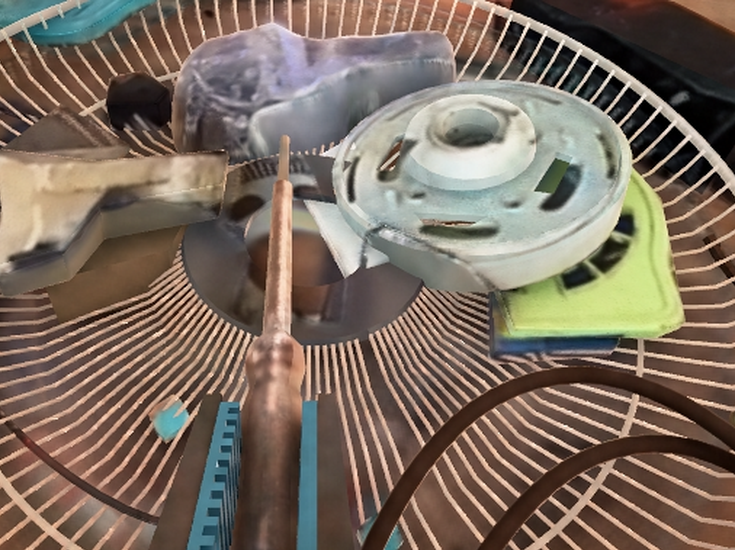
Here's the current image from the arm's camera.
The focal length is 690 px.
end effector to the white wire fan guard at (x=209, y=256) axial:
0.11 m
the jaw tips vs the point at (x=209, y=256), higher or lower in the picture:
lower
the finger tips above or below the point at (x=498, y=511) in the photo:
above
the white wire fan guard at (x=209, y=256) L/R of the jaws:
left
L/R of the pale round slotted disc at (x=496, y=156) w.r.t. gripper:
right
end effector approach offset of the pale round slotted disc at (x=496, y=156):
0.14 m
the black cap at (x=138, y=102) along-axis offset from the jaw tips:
0.19 m
